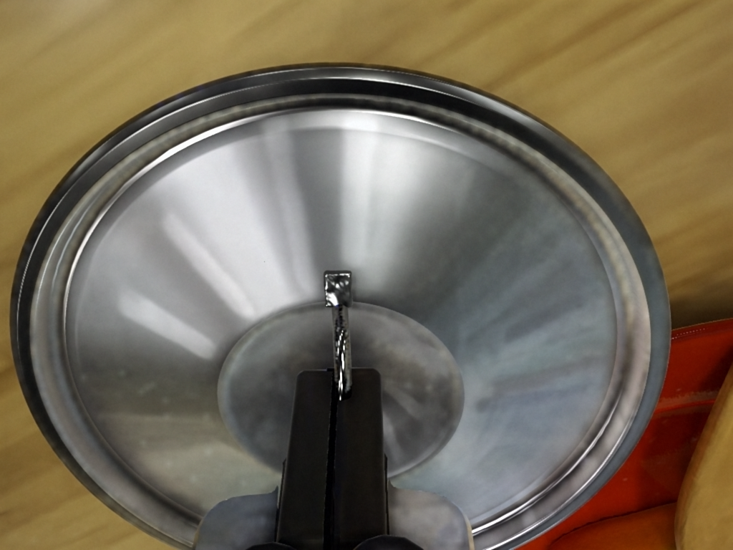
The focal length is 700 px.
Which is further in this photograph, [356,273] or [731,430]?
[731,430]

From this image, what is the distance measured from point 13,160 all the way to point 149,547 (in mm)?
150

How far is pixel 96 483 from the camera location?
5.73 inches

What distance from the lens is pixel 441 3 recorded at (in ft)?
0.50

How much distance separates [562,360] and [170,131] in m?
0.08

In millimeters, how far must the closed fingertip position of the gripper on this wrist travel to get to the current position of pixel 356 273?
28

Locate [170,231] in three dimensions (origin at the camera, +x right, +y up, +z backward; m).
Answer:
(-0.033, 0.007, -0.117)

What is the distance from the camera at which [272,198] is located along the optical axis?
113 millimetres

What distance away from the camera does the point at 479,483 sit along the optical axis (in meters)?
0.15

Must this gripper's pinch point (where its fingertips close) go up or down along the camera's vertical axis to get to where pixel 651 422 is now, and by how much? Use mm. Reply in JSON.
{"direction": "down", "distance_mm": 22}

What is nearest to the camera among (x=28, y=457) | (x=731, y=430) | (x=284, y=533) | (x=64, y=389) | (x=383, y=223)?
(x=284, y=533)

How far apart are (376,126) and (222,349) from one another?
47 millimetres

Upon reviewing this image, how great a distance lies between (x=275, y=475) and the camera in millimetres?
140

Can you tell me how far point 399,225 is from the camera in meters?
0.11

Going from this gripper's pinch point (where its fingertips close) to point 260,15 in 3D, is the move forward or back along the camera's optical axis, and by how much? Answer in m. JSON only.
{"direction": "forward", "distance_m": 0.023}

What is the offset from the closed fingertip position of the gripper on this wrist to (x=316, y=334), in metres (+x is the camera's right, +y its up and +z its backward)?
(-0.005, 0.013, -0.001)

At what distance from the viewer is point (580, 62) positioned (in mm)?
159

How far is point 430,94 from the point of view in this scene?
102 mm

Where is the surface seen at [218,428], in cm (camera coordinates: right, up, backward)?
(-2.8, -2.9, -13.4)

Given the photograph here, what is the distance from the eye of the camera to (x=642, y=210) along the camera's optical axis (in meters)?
0.18

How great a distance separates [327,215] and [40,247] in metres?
0.05

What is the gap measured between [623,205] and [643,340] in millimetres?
29

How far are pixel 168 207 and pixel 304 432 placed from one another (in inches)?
1.70

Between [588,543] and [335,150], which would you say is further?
[588,543]

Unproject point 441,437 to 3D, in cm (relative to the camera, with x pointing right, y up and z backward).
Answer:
(1.4, -3.1, -13.5)

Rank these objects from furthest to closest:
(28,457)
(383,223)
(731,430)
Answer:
1. (28,457)
2. (731,430)
3. (383,223)

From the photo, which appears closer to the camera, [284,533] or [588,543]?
[284,533]
